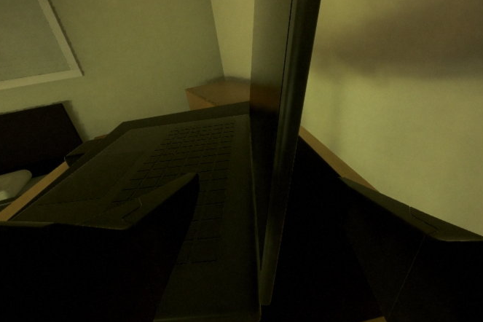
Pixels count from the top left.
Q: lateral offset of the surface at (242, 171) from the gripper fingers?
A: Should be 0.7 inches left.
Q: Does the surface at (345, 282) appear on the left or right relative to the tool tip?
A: It's right for the surface at (345, 282).
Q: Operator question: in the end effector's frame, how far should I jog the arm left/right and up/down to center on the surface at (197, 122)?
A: It's 4.2 inches left and 1.7 inches down.
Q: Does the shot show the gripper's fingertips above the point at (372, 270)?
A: Yes.
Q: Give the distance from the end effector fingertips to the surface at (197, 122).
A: 12.4 inches in a straight line.
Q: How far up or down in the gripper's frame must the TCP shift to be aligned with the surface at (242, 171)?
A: Shift 1.8 inches down.
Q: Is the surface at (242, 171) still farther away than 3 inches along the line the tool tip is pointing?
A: yes
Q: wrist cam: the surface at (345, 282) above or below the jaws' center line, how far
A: Should be 3.3 inches down.
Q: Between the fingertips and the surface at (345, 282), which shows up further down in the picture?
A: In the picture, the surface at (345, 282) appears further down.
